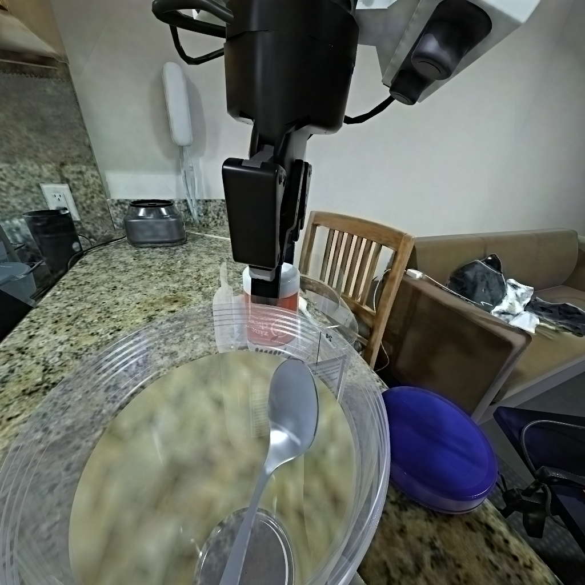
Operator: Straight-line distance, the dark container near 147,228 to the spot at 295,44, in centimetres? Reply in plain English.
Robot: About 74.2cm.
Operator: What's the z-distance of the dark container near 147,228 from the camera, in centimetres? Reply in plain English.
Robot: I'd say 71.6cm.
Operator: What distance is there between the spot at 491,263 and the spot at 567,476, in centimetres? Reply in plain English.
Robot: Approximately 139.7cm.
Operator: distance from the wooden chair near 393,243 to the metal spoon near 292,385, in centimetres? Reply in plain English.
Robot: Best guess: 79.1cm.
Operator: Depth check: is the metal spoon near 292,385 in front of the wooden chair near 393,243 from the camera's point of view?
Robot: yes
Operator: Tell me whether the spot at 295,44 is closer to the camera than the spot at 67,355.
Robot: yes
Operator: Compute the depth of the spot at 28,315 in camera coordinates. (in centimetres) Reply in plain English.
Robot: The depth is 41.0cm.
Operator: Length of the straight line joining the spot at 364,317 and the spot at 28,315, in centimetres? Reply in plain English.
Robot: The distance is about 90.9cm.
